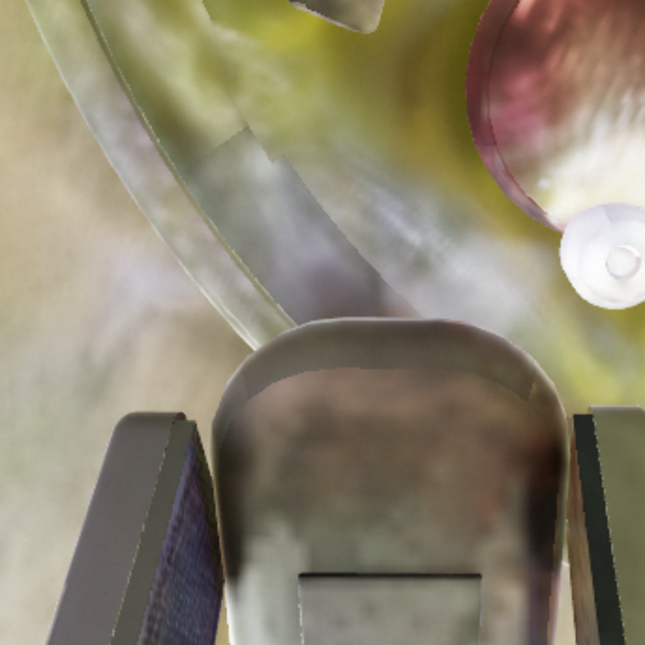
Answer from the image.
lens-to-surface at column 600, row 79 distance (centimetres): 13.0
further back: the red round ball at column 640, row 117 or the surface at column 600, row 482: red round ball at column 640, row 117
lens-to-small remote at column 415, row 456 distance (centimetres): 9.6
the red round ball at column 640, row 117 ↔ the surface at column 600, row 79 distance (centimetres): 0.7
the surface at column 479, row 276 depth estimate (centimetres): 15.8
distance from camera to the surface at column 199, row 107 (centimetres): 13.6
